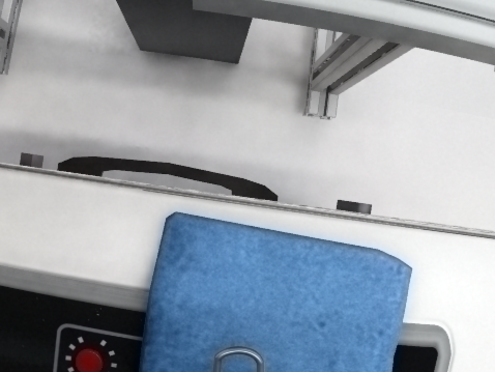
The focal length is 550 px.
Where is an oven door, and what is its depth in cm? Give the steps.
Position in the image: (90, 166)
Opposite edges: (66, 160), (269, 188)
Size in pixels = sqrt((269 - 66)**2 + (188 - 160)**2) = 205 px
True size ~ 15.3 cm
Depth = focal length * true size / size in pixels = 550 * 15.3 / 205 = 41.0 cm
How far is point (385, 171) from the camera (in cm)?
75.5
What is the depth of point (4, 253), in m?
0.225
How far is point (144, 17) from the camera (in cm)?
58.1
